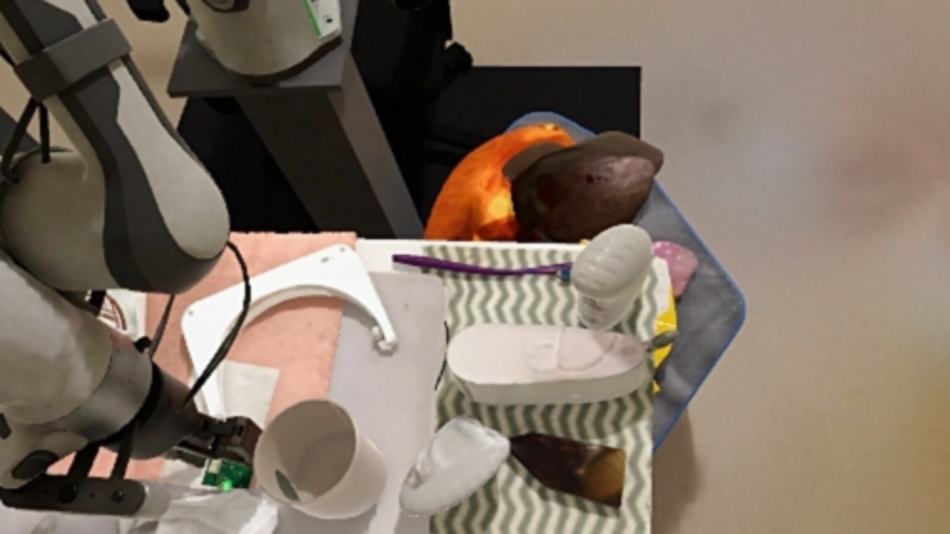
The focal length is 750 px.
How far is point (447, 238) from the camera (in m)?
1.24
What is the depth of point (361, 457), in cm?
65.4
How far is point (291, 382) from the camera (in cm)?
78.8
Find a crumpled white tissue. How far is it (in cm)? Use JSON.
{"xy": [240, 514], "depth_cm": 71.8}
